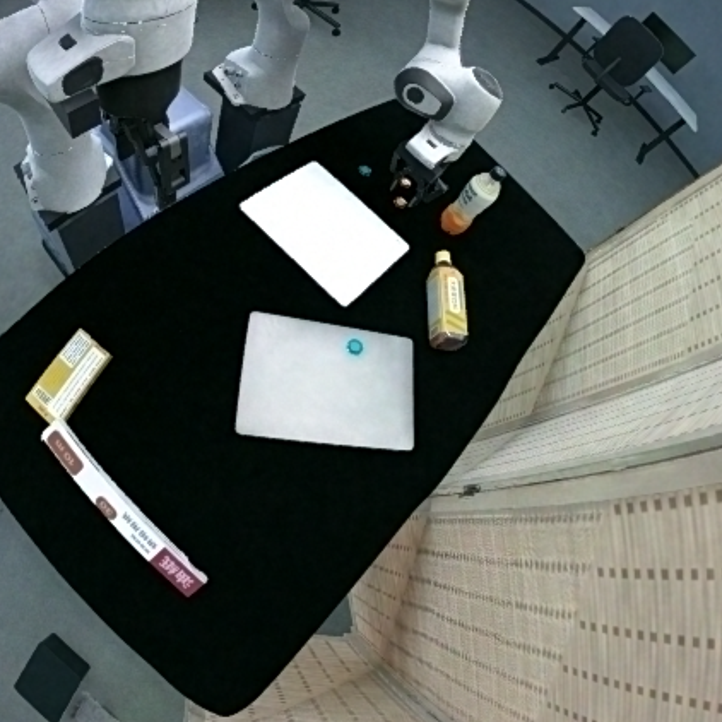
Camera-to-silver laptop at (310,397) range?
(1) 69.7 cm
(2) 150.2 cm
(1) 69.7 cm
Camera-to-yellow box at (91,358) range?
(1) 36.8 cm
(2) 23.0 cm
(3) 58.8 cm
(3) 58.8 cm
Camera-to-yellow capped drink bottle at (447,327) range?
(1) 50.3 cm
(2) 77.6 cm
(2) 77.6 cm
Camera-to-black box at (40,676) range?
(1) 699.0 cm
(2) 334.5 cm
(3) 76.6 cm
(4) 160.0 cm
(3) 76.6 cm
Camera-to-pixel (305,609) range?
(1) 210.5 cm
(2) 137.9 cm
(3) 59.3 cm
(4) 90.4 cm
(3) 59.3 cm
Camera-to-whiteboard at (337,236) range?
(1) 132.3 cm
(2) 51.8 cm
(3) 82.8 cm
(4) 32.4 cm
(3) 82.8 cm
Estimate how far from the lens pixel (656,538) is.
(1) 151.5 cm
(2) 89.0 cm
(3) 52.3 cm
(4) 30.7 cm
(4) 30.7 cm
Please estimate how far the silver laptop at (310,397) lies from the whiteboard at (337,236).
(1) 7.9 cm
(2) 33.5 cm
(3) 69.1 cm
(4) 16.2 cm
(2) 33.5 cm
